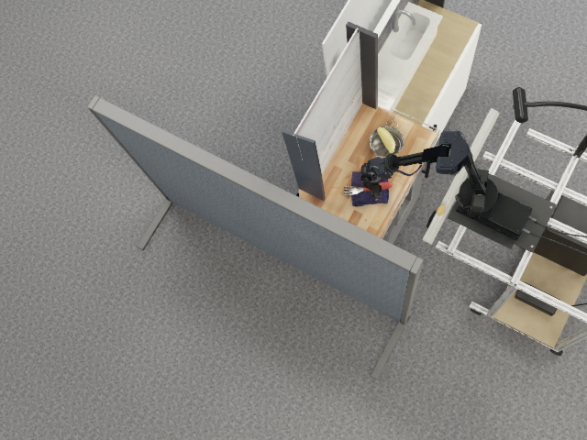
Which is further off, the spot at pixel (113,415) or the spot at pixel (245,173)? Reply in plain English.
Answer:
Of the spot at pixel (113,415) and the spot at pixel (245,173), the one with the larger depth is the spot at pixel (113,415).
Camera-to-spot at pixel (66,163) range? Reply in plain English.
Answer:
From the lens, the spot at pixel (66,163) is about 2.92 m away.
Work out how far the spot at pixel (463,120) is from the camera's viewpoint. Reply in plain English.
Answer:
The spot at pixel (463,120) has a depth from the camera of 2.79 m.
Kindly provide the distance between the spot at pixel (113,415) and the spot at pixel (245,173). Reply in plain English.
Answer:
A string stretched from the spot at pixel (113,415) to the spot at pixel (245,173) would measure 1.20 m.
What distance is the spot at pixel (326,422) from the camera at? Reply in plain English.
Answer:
The camera sees the spot at pixel (326,422) at a depth of 2.51 m.
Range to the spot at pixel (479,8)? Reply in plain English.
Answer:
The camera is separated from the spot at pixel (479,8) by 2.92 m.
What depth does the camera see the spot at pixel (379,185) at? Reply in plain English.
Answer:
The distance between the lens and the spot at pixel (379,185) is 2.04 m.
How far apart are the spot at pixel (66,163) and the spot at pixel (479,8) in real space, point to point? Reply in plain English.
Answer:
The distance from the spot at pixel (66,163) to the spot at pixel (479,8) is 1.81 m.
